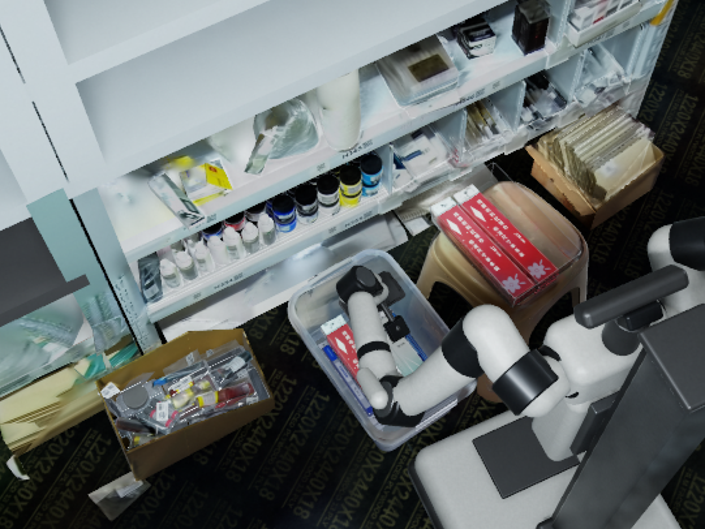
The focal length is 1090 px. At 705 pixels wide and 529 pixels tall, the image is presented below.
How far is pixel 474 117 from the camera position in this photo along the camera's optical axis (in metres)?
2.766

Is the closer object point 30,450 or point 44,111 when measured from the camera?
point 44,111

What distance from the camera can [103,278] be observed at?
2.304 meters

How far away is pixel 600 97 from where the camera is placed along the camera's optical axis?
2.781 meters

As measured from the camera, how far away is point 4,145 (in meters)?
1.806

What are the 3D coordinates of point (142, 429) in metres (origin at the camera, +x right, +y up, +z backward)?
(-0.507, -0.397, -2.644)

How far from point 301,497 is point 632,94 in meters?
1.365

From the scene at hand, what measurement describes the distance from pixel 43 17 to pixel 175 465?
4.532ft

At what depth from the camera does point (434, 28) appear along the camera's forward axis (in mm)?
2177

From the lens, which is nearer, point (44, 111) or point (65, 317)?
point (44, 111)

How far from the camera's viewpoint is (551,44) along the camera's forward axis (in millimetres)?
2510

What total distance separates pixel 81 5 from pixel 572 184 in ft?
5.119

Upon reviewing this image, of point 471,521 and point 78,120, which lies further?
point 471,521

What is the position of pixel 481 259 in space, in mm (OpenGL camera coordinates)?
(282, 11, -2385)

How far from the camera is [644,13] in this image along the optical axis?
257.5 centimetres

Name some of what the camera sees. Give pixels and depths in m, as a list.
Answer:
- cardboard box (154, 450): 2.562 m

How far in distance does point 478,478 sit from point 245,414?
0.601 metres

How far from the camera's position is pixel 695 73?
3.234 metres
